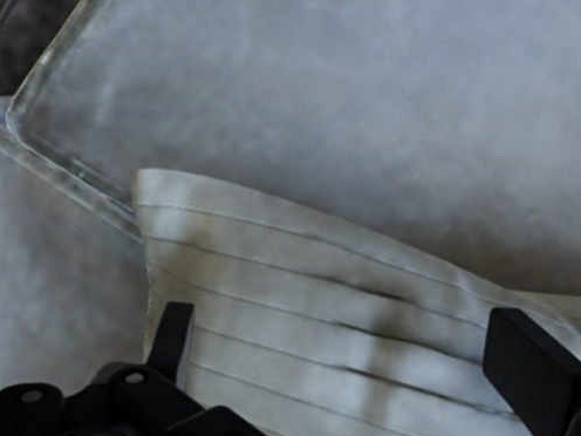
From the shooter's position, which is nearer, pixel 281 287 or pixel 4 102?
pixel 281 287

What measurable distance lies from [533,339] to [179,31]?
198 mm

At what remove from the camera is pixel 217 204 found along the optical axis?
18.1 centimetres

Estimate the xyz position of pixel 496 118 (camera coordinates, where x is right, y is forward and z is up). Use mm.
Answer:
(97, 271, 47)

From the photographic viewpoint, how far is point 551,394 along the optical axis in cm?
13.0

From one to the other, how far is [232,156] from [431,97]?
9.8cm

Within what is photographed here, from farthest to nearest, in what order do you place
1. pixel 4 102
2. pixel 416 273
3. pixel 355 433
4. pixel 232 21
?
pixel 4 102, pixel 232 21, pixel 416 273, pixel 355 433

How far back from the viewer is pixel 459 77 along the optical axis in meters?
0.26

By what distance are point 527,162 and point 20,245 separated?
260mm

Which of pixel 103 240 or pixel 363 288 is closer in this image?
pixel 363 288

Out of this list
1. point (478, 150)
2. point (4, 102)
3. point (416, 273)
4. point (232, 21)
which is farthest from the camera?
point (4, 102)

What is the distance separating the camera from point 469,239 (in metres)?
0.29

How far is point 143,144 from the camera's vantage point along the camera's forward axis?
0.871 feet

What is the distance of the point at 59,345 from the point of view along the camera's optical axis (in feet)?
0.92

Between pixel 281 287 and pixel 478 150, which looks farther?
pixel 478 150

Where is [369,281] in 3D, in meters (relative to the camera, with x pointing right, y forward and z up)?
(0.025, 0.179, -0.021)

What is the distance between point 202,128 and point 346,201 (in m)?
0.08

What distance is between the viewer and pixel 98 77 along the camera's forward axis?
10.22 inches

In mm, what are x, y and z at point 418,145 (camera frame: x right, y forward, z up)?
(61, 270, 35)

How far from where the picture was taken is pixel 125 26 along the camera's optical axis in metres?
0.26

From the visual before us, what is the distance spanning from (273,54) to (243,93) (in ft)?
0.07

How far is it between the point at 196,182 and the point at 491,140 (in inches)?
6.21

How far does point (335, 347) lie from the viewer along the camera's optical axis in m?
0.17
